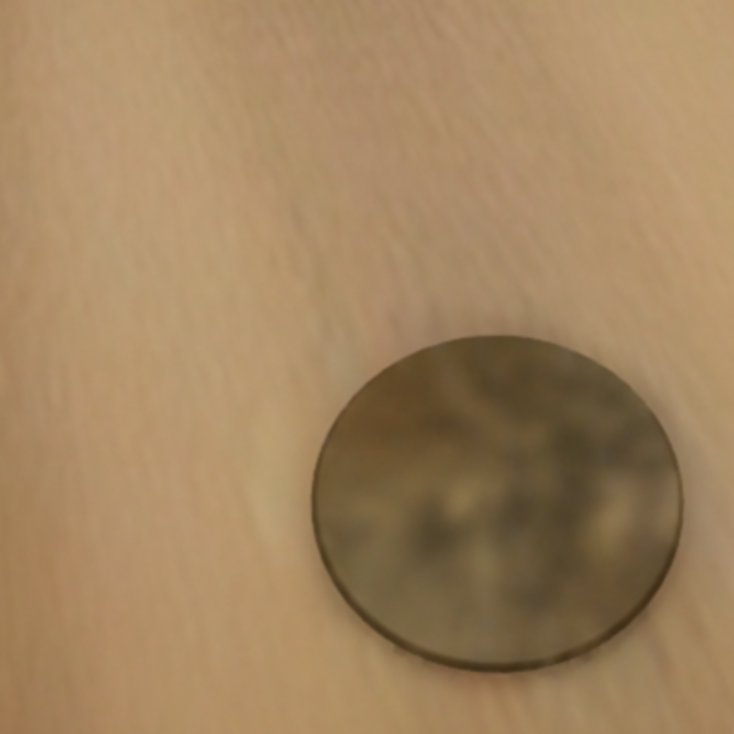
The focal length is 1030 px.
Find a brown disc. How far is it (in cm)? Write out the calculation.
Position in the image: (549, 470)
Edges: (311, 504), (684, 504)
Apparent size = 684 − 311 = 373 px
Physical size ≈ 5.0 cm
Depth = focal length × physical size / apparent size = 1030 × 5.0 / 373 = 13.8 cm
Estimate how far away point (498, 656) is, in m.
0.128
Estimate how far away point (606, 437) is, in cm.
14.4
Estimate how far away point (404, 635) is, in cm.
13.0
